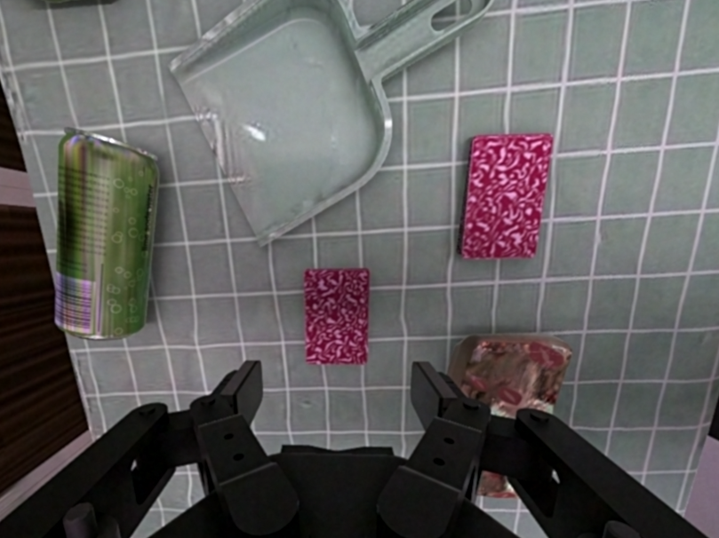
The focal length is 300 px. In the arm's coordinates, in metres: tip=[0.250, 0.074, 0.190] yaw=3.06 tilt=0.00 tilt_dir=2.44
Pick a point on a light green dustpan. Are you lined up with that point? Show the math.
Light green dustpan: at (294, 113)
Going straight down, the gripper lands at: (334, 316)
Gap right in the image ≈ -0.031 m
Gap up in the image ≈ 0.162 m
Image right, in the arm's axes = (cos(yaw), sin(yaw)) = (cos(3.06), sin(3.06)) = (-0.997, 0.082)
Image up, in the arm's axes = (-sin(yaw), cos(yaw)) = (-0.082, -0.997)
Move = gap right · image right + gap up · image up = -0.031 · (-0.997, 0.082) + 0.162 · (-0.082, -0.997) = (0.018, -0.164) m
Target = tip + move = (0.250, 0.074) + (0.018, -0.164) = (0.268, -0.090) m
Distance to move = √(0.018² + (-0.164)²) = 0.165 m
Lined up (within 0.02 m)? 0.165 ≥ 0.02, so no
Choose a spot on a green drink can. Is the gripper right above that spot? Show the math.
Green drink can: at (108, 178)
Going straight down, the gripper lands at: (334, 316)
Gap right in the image ≈ -0.150 m
Gap up in the image ≈ 0.108 m
Image right, in the arm's axes = (cos(yaw), sin(yaw)) = (cos(3.06), sin(3.06)) = (-0.997, 0.082)
Image up, in the arm's axes = (-sin(yaw), cos(yaw)) = (-0.082, -0.997)
Move = gap right · image right + gap up · image up = -0.150 · (-0.997, 0.082) + 0.108 · (-0.082, -0.997) = (0.141, -0.120) m
Target = tip + move = (0.250, 0.074) + (0.141, -0.120) = (0.391, -0.046) m
Distance to move = √(0.141² + (-0.120)²) = 0.185 m
Lined up (within 0.02 m)? 0.185 ≥ 0.02, so no
